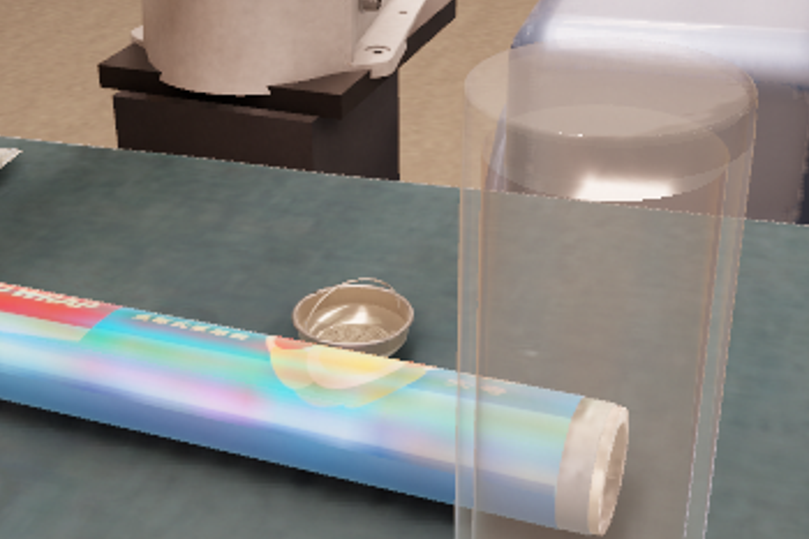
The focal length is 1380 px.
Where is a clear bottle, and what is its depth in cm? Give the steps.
Location: (620, 385)
Endpoints: (458, 365), (725, 369)
Apparent size = √((725 − 458)² + (369 − 365)²) = 267 px
Real size ≈ 6.4 cm
Depth = focal length × real size / apparent size = 1380 × 6.4 / 267 = 33.1 cm
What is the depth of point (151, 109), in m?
0.869
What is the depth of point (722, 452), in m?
0.510
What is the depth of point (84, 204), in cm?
73.1
